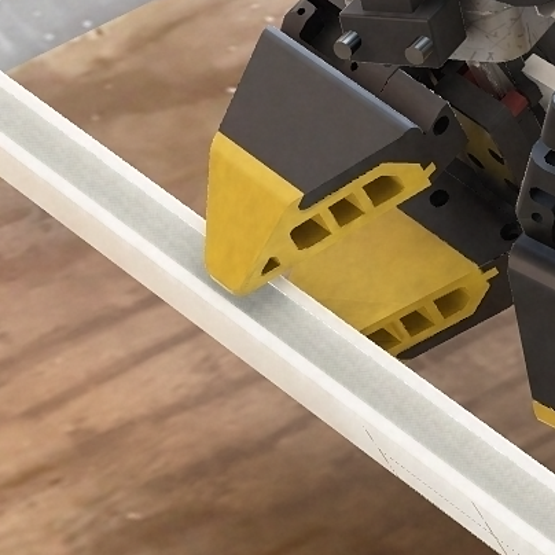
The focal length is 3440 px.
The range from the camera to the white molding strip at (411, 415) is 91.4 centimetres.
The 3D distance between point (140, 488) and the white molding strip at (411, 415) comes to 11.3 centimetres.
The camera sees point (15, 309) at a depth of 105.3 centimetres.
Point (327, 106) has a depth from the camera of 92.5 centimetres.
